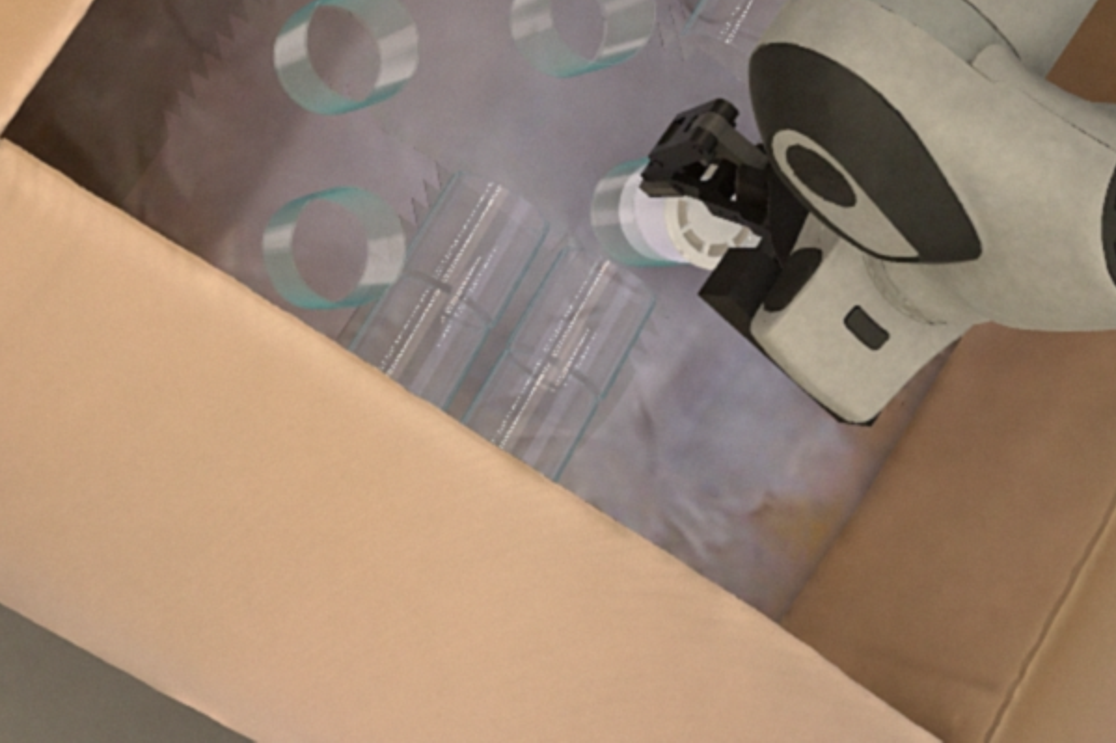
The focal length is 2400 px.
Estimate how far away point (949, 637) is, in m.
1.112
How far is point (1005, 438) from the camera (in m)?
1.182
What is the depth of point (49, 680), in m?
1.734
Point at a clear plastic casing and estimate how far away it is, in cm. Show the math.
Location: (299, 293)
Opposite edges: (264, 267), (404, 232)
Span in pixels = √((404 − 264)² + (267 − 232)²) = 144 px
Physical span ≈ 6.9 cm
Distance = focal length × physical span ÷ span in pixels = 2400 × 6.9 ÷ 144 = 115.0 cm
